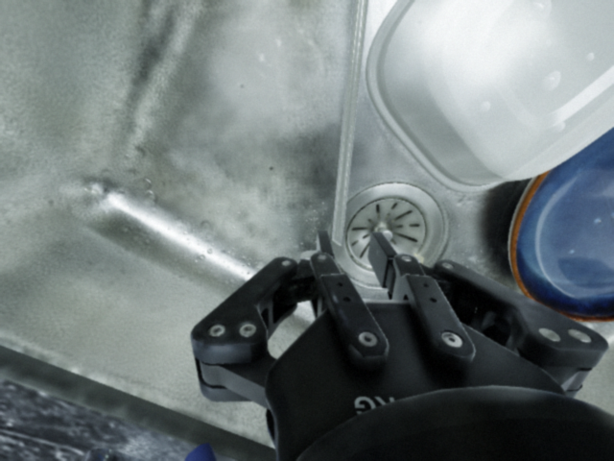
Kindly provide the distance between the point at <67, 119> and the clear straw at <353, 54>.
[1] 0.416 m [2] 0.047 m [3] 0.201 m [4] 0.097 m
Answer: [3]
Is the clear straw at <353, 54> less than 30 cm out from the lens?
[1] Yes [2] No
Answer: [1]
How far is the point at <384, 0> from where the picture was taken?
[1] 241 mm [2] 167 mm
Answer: [2]
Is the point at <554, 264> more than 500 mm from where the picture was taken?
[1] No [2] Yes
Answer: [1]
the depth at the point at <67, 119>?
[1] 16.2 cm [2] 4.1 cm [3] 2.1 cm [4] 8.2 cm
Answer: [1]
